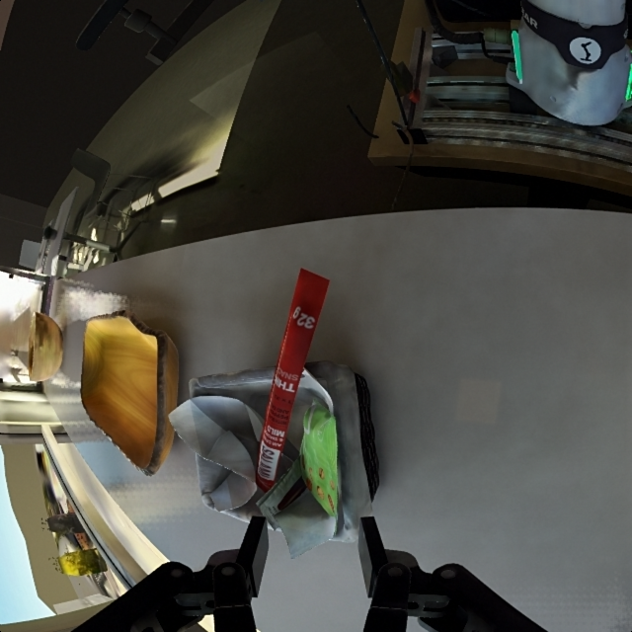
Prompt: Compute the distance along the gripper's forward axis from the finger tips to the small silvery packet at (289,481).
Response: 116 millimeters

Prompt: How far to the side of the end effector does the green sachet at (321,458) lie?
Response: Right 5 millimeters

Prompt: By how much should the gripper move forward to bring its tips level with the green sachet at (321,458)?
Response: 73 millimeters

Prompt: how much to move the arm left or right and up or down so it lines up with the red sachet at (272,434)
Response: Left 36 millimeters / up 10 millimeters

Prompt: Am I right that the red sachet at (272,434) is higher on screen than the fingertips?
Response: Yes

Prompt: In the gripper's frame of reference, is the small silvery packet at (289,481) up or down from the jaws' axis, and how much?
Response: Down 34 millimeters

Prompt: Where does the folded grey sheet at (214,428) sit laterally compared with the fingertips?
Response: Left 107 millimeters

